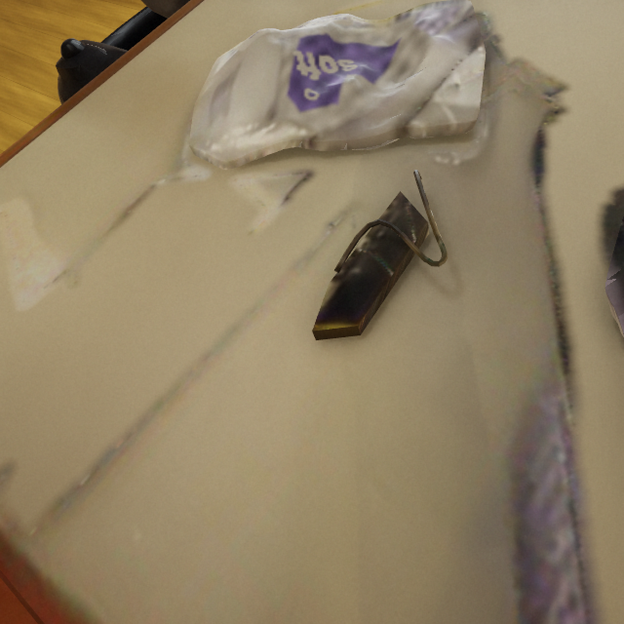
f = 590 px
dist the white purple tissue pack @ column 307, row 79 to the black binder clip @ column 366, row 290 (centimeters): 10
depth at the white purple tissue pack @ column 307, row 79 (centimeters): 21
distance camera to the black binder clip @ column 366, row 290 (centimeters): 16
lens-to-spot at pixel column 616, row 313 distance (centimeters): 14
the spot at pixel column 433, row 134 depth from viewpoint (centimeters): 19
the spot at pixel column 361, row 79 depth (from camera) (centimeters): 21
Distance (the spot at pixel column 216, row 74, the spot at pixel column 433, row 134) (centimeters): 10
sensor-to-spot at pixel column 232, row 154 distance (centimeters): 21
